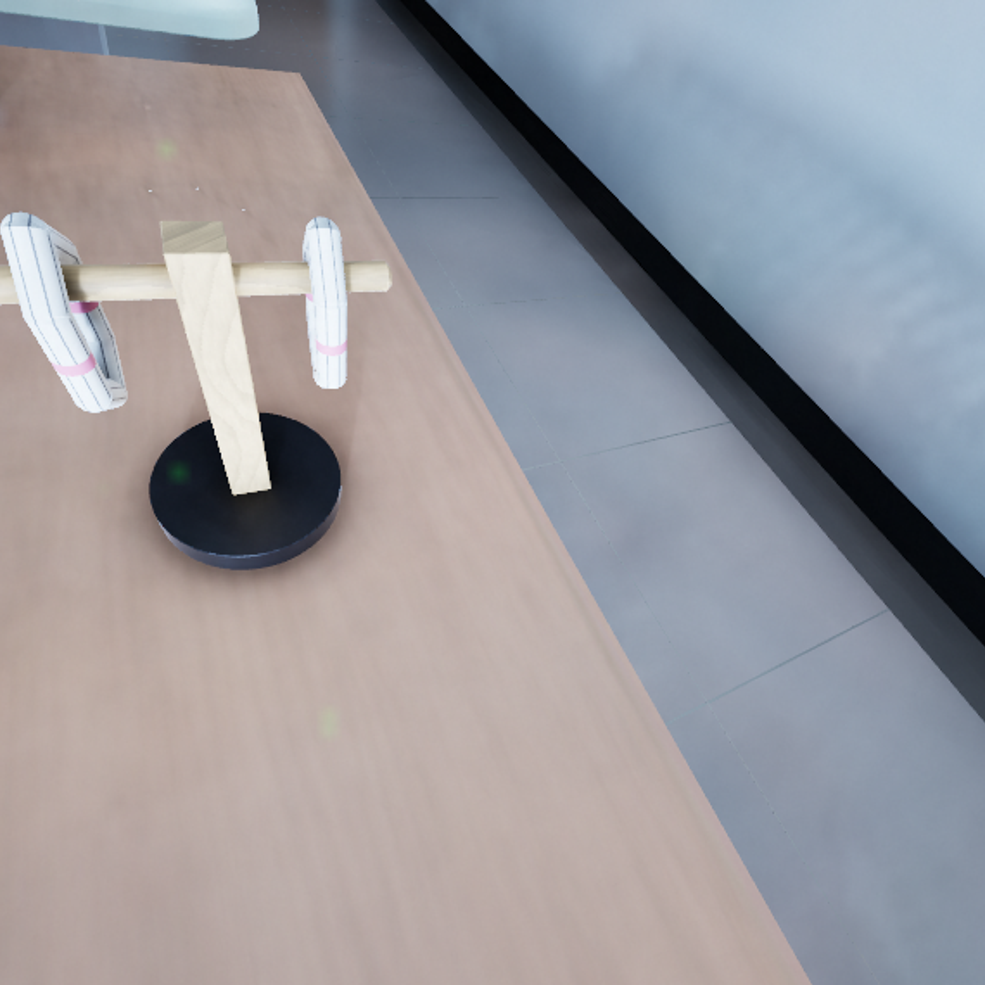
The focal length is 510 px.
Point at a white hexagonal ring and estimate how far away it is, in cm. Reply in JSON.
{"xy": [33, 246], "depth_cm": 9.3}
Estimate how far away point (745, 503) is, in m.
1.308
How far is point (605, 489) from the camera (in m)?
1.234
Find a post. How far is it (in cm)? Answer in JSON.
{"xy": [282, 489], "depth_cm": 17.4}
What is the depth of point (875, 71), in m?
1.161
